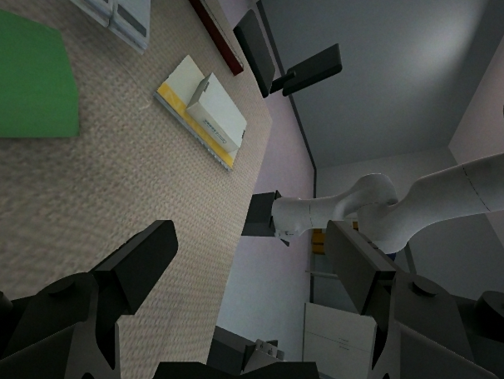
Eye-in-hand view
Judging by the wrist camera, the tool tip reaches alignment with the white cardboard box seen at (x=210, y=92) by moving up.
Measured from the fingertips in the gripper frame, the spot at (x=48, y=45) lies 0.169 metres left, 0.121 metres up and 0.086 metres forward.
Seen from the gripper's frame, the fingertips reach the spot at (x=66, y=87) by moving 0.166 metres left, 0.092 metres up and 0.085 metres forward.
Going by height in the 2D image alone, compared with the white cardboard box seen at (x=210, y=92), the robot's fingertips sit lower.
